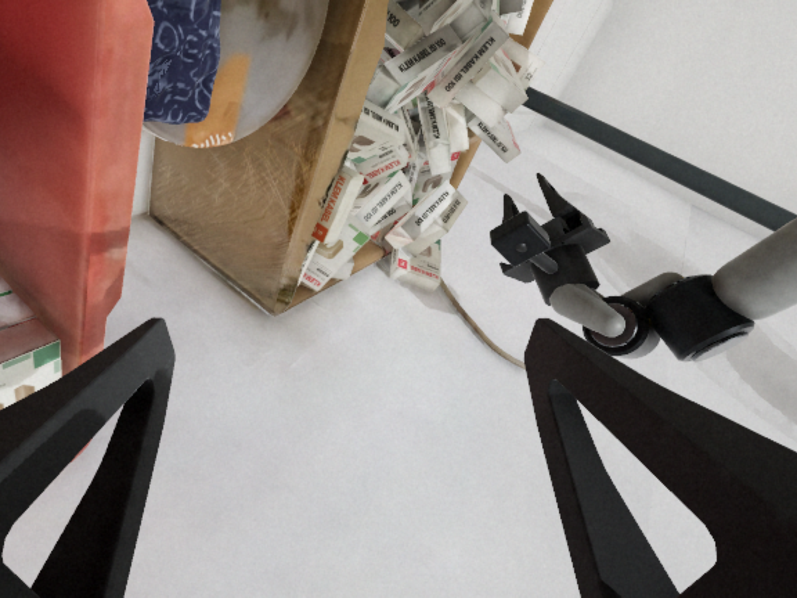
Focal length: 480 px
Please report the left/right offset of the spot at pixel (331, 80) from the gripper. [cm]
left 0.8 cm
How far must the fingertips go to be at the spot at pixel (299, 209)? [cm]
32.1 cm
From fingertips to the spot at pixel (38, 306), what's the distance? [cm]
24.1 cm
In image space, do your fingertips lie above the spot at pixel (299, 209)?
no
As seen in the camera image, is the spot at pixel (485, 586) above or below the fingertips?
below
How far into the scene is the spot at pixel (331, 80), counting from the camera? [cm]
36.4 cm
